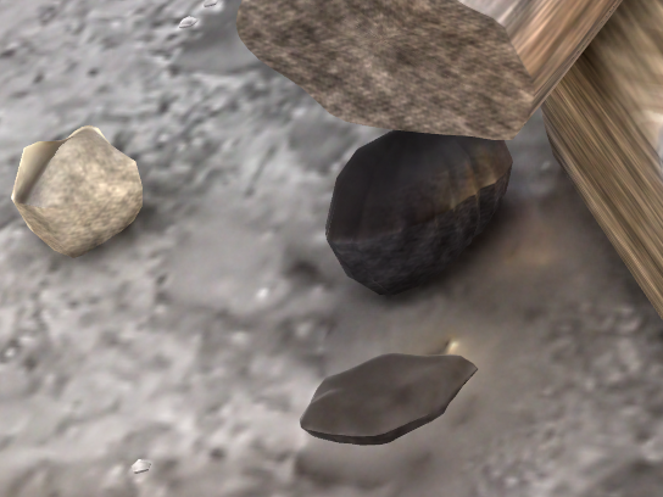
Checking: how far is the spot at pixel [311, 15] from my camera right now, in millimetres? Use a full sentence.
The spot at pixel [311, 15] is at a depth of 845 mm.
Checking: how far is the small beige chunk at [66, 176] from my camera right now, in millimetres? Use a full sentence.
The small beige chunk at [66, 176] is at a depth of 976 mm.
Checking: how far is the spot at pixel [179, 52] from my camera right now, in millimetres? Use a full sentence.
The spot at pixel [179, 52] is at a depth of 1067 mm.
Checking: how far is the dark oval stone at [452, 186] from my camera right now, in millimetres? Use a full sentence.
The dark oval stone at [452, 186] is at a depth of 938 mm.
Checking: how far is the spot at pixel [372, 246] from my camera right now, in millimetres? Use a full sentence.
The spot at pixel [372, 246] is at a depth of 924 mm.
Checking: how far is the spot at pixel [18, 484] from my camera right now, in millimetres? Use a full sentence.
The spot at pixel [18, 484] is at a depth of 919 mm.
